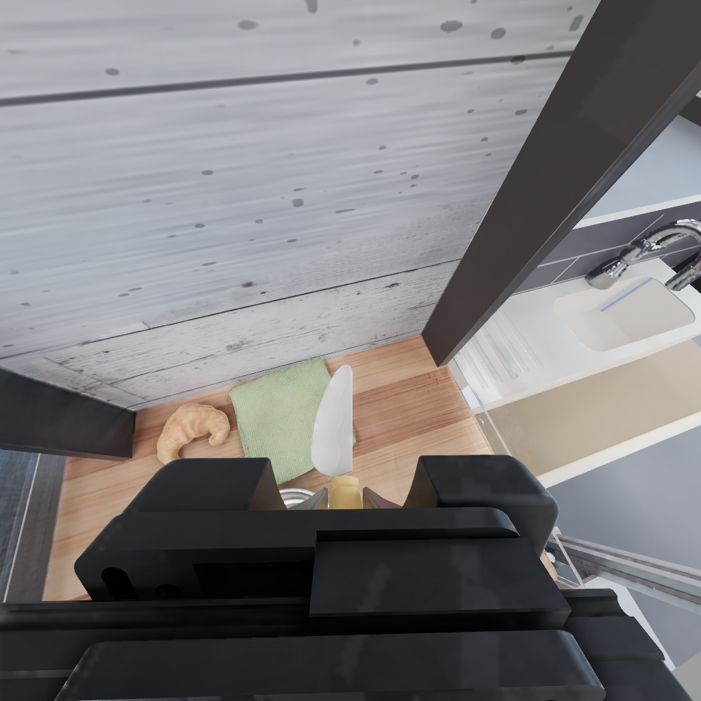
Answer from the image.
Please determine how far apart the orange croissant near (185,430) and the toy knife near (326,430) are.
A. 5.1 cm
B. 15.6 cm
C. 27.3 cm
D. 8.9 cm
B. 15.6 cm

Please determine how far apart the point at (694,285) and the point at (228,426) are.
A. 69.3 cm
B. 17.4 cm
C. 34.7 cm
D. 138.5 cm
A. 69.3 cm

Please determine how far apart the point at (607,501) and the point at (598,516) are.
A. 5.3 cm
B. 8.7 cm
A. 5.3 cm

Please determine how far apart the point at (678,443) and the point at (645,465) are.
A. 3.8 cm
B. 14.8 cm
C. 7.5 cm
B. 14.8 cm

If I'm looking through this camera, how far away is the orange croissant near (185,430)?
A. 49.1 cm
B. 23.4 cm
B. 23.4 cm

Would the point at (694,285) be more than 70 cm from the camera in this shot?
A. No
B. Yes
A. No

